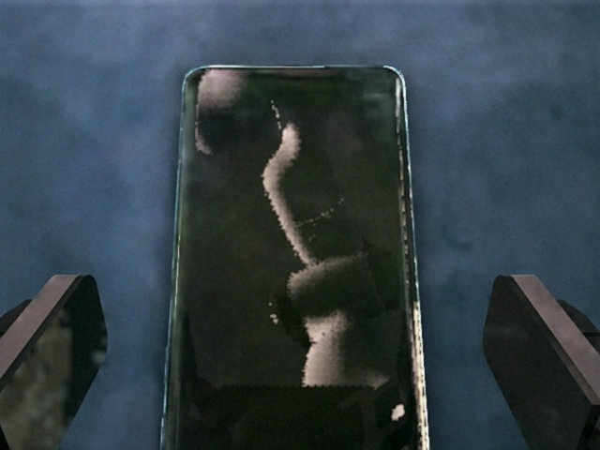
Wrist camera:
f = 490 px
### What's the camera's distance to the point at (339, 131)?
6.2 inches

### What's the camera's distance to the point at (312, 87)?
6.4 inches

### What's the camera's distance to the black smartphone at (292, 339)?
5.6 inches

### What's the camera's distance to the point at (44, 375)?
3.3 inches

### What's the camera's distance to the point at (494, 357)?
4.1 inches

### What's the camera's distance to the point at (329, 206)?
6.0 inches

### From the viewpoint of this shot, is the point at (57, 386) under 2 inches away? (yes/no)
No

